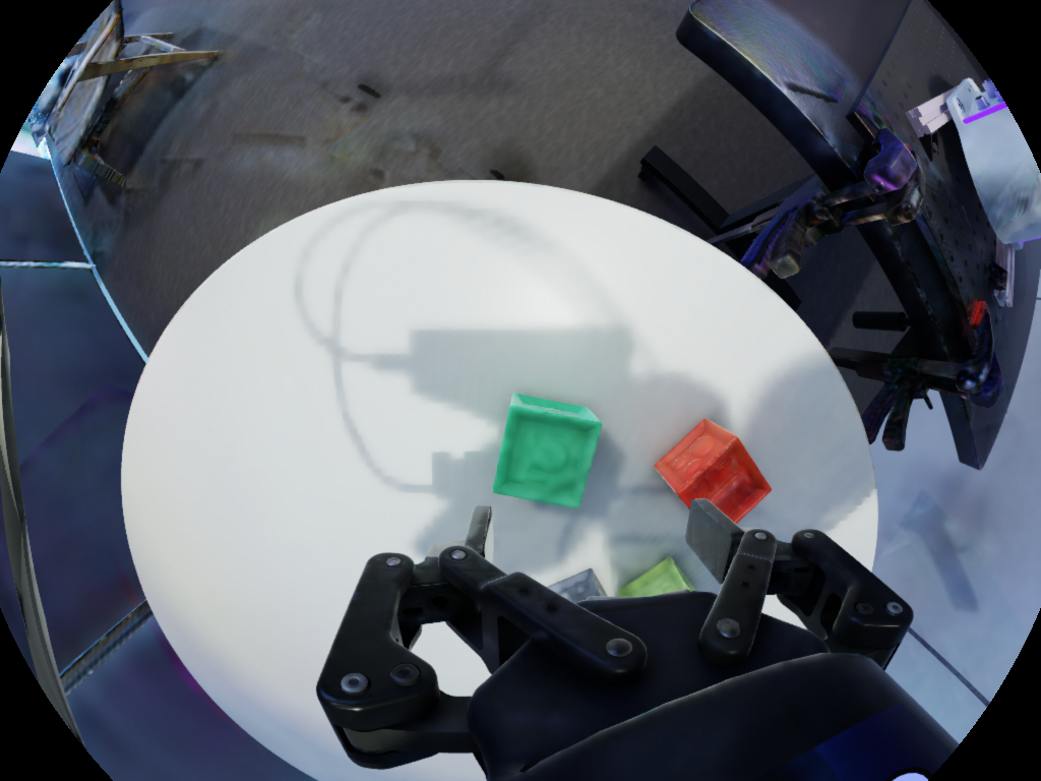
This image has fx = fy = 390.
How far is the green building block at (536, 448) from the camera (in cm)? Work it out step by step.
Actual span ≈ 5.3 cm
Opposite edges: (502, 442), (592, 460)
Apparent span = √((592 - 502)² + (460 - 442)²) = 92 px
Distance = focal length × actual span / apparent span = 390 × 5.3 / 92 = 22.5 cm
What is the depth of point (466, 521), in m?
0.283
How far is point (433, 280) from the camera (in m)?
0.257
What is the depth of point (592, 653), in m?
0.061
